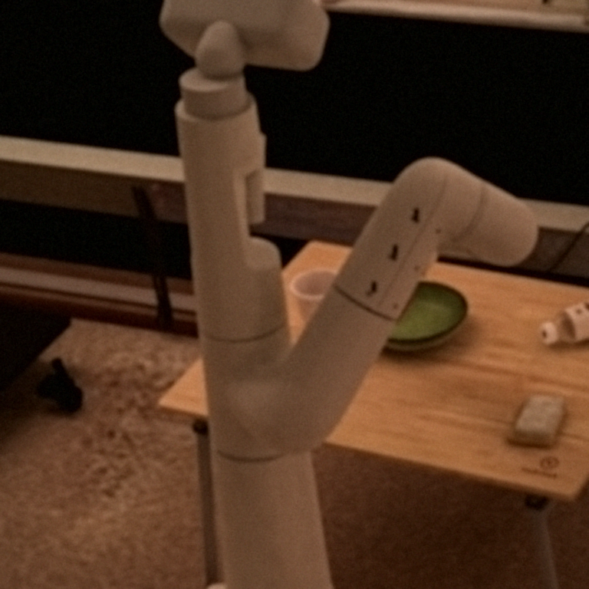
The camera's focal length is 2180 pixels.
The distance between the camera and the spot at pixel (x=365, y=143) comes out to 4.66 metres.
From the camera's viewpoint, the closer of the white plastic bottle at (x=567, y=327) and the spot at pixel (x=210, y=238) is the spot at pixel (x=210, y=238).
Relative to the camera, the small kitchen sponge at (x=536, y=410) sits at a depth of 3.76 metres.
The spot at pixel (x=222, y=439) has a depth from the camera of 3.41 metres.
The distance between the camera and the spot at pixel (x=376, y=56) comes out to 4.53 metres.
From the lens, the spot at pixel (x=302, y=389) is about 3.22 metres away.
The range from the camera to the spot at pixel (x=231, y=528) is 3.49 metres.
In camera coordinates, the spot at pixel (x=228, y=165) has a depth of 3.17 metres.
